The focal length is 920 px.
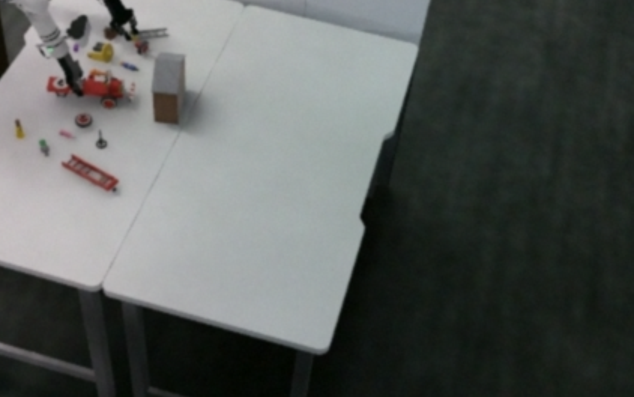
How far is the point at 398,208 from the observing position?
3.536m

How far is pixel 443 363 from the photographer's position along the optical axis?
3.124 metres

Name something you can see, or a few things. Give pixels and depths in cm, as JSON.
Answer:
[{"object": "house", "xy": [167, 92], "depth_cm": 258.7}, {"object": "chassis", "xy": [110, 84], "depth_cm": 268.0}]

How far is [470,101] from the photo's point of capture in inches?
155.52

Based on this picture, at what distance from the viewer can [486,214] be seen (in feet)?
11.673

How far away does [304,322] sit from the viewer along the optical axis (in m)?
2.304

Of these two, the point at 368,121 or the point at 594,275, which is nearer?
the point at 368,121

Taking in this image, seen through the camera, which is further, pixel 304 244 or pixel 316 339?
pixel 304 244

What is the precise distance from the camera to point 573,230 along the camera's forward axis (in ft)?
11.633

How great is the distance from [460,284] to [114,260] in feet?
4.673

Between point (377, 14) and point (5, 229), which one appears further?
point (377, 14)

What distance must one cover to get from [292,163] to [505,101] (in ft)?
5.358

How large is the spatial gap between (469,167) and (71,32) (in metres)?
1.780

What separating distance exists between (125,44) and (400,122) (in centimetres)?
101.8

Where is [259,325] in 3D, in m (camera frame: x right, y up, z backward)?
(-0.144, -0.316, -2.289)

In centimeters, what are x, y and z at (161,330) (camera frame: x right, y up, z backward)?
(-52.4, -44.3, -310.5)

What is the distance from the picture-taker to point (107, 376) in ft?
9.082

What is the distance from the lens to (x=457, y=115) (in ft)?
12.762
